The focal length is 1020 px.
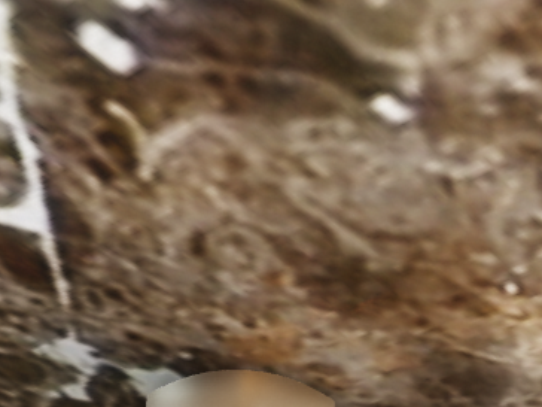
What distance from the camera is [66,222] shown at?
94 millimetres

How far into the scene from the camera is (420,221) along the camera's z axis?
9.3cm

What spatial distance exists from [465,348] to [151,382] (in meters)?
0.035

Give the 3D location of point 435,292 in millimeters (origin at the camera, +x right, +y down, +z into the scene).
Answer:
(16, 9, 102)

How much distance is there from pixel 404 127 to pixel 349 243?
0.64 inches

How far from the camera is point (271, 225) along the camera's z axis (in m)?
0.094

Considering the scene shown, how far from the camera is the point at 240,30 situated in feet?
0.247

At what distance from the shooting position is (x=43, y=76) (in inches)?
3.13

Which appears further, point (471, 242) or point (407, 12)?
point (471, 242)

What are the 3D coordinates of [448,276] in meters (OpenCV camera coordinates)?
(0.017, 0.007, 0.099)

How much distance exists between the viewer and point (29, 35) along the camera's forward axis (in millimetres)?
76

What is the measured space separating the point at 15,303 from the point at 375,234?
3.8cm

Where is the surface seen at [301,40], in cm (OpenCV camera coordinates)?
(0.2, -1.2, 7.6)

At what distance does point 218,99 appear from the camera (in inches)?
3.19

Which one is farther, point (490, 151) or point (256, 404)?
point (256, 404)

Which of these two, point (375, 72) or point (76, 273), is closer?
point (375, 72)

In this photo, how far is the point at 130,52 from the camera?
7.7 centimetres

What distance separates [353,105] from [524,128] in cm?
1.4

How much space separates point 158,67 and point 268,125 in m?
0.011

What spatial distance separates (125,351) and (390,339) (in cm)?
2.9

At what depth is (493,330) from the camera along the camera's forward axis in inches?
4.21
